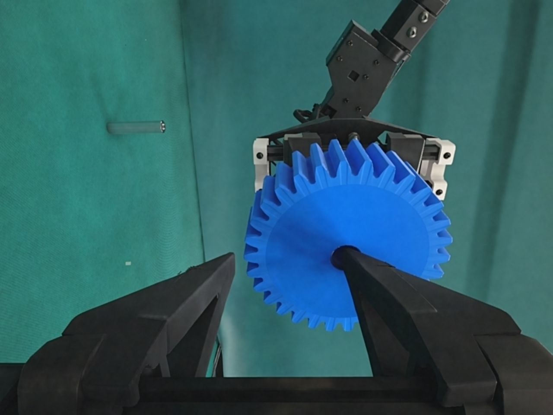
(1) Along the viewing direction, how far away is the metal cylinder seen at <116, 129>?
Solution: about 33.3 centimetres
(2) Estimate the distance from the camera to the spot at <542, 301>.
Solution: about 71.7 centimetres
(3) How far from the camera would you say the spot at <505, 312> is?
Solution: about 8.8 centimetres
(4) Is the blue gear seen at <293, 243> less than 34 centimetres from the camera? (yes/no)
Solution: yes
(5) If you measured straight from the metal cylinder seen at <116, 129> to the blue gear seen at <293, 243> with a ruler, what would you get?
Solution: about 25.2 centimetres
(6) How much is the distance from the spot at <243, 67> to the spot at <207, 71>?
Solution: about 6.2 centimetres
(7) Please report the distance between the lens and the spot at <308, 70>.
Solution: about 59.4 centimetres
